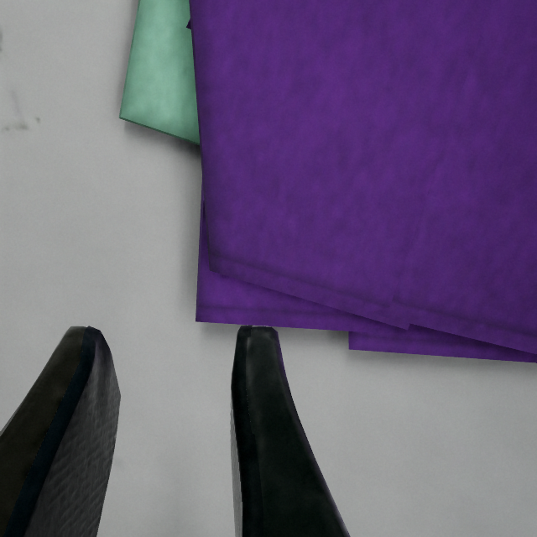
| the point at (127, 73) left-right relation to gripper | left |
| the point at (49, 98) along-axis offset from the fingertips | 8.1 cm |
| the point at (159, 85) distance from fingertips | 7.4 cm |
| tool tip to the point at (127, 73) along axis | 7.5 cm |
